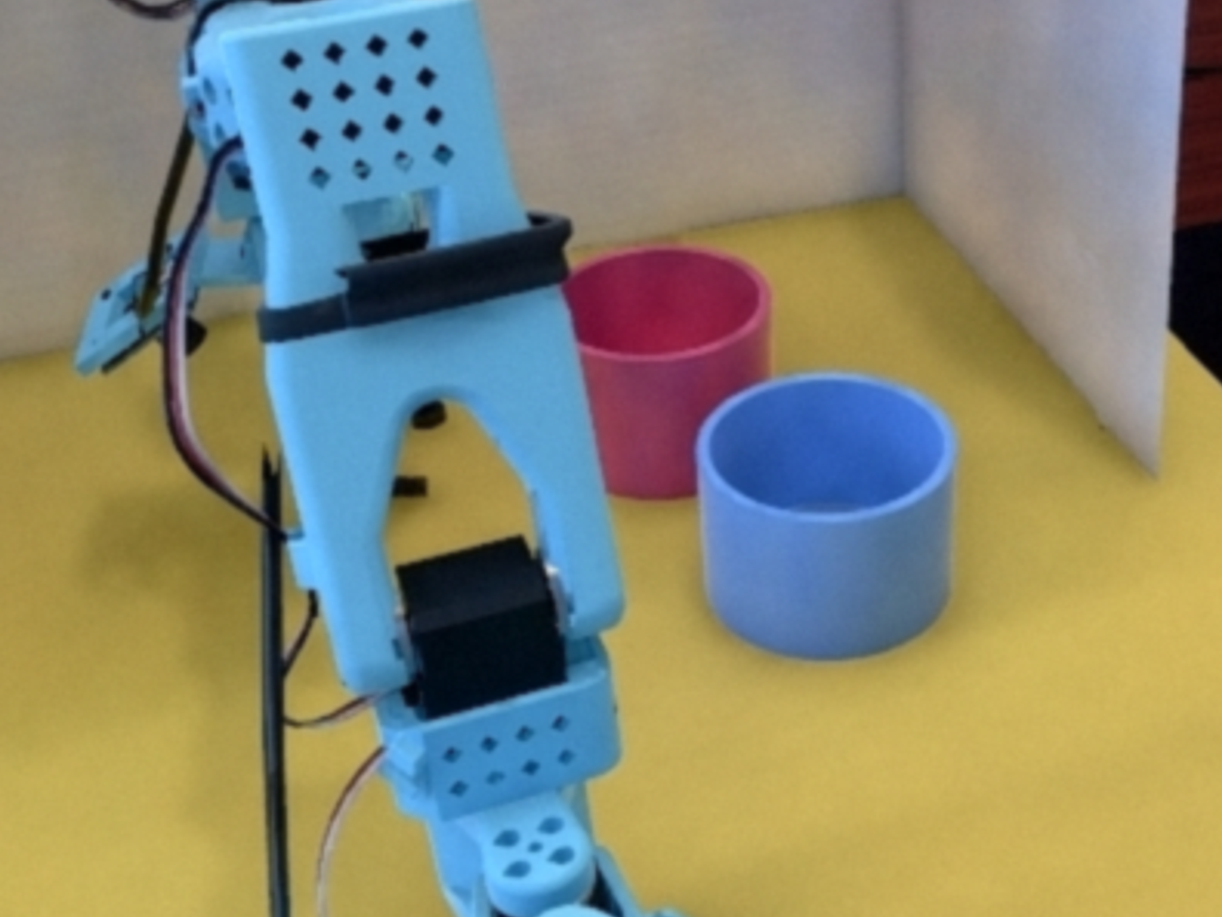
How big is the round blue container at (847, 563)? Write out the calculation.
Physical size ≈ 7.8 cm
Edge pixels: (700, 517), (952, 517)
Size in the image = 952 - 700 = 252 px
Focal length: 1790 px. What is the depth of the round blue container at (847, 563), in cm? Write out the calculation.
Depth = focal length × physical size / size in the image = 1790 × 7.8 / 252 = 55.4 cm
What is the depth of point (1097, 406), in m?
0.660
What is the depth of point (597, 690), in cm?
40.0
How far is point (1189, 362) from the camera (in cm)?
69.2
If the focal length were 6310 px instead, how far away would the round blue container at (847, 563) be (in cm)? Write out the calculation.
Depth = focal length × physical size / size in the image = 6310 × 7.8 / 252 = 195.3 cm
